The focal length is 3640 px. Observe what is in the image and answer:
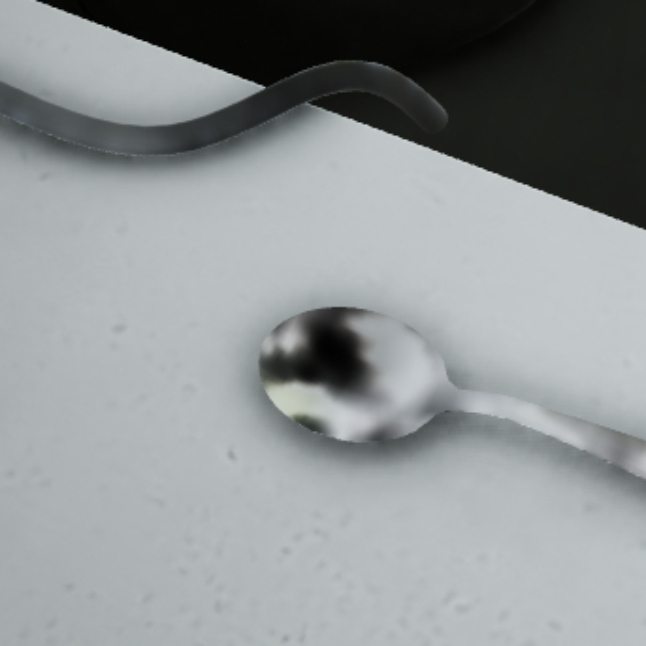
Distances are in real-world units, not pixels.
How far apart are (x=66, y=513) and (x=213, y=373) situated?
0.172ft

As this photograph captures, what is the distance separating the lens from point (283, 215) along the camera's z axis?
0.928 meters

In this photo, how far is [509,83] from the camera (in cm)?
141.7

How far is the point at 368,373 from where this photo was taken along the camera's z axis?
0.899 m

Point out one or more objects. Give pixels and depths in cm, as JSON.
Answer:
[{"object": "metal spoon", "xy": [319, 364], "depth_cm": 90.0}]

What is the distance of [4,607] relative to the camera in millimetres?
871

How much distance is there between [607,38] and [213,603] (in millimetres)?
601

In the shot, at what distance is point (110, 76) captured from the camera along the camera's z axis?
95.2cm

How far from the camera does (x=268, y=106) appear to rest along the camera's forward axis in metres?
0.936

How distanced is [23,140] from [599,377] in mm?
163

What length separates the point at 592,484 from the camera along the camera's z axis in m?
0.884

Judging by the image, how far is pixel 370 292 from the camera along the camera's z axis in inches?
36.02

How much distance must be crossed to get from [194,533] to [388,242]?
0.096m

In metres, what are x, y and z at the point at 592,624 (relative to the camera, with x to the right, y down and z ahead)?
(0.064, 0.071, 0.864)

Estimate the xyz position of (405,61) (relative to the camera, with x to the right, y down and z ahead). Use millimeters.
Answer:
(32, -102, 1414)
